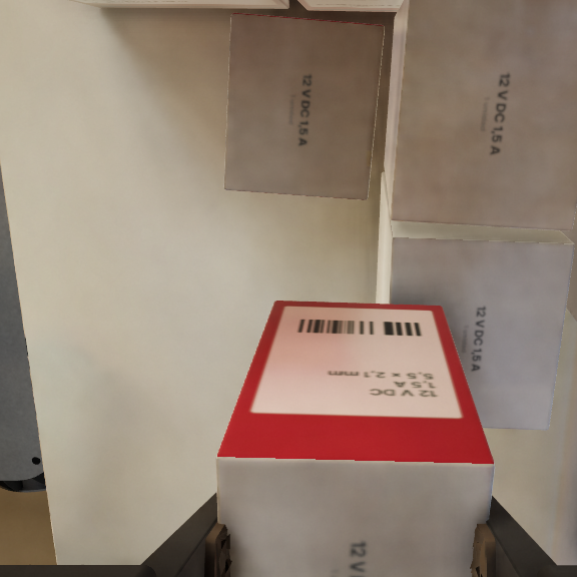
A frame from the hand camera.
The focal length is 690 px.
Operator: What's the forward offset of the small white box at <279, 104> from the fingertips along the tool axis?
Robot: I'd say 2.7 inches.
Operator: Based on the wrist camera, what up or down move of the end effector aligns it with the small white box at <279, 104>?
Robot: A correction of 5.2 inches up.
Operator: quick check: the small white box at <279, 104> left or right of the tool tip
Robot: Confirmed: left.
